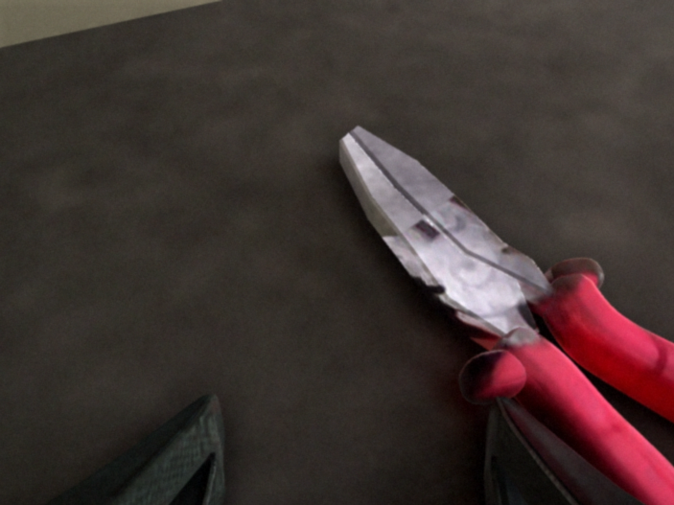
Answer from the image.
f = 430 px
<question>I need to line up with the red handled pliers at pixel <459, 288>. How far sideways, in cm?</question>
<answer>2.6 cm to the right or so.</answer>
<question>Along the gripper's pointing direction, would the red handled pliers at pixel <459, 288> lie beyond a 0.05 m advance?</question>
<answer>no</answer>
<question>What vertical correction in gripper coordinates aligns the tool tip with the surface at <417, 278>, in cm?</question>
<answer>Move the gripper 2.0 cm up.</answer>
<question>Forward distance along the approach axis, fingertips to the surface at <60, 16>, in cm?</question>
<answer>About 14.2 cm.</answer>
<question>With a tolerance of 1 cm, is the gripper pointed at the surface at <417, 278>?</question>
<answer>no</answer>
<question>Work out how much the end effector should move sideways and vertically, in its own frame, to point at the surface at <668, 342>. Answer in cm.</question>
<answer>It's 7.2 cm to the right and 1.5 cm up in the gripper's frame.</answer>
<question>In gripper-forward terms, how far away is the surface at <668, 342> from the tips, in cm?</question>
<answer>The surface at <668, 342> is 0.9 cm ahead.</answer>
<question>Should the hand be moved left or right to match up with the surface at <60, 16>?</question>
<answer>It's left for the surface at <60, 16>.</answer>
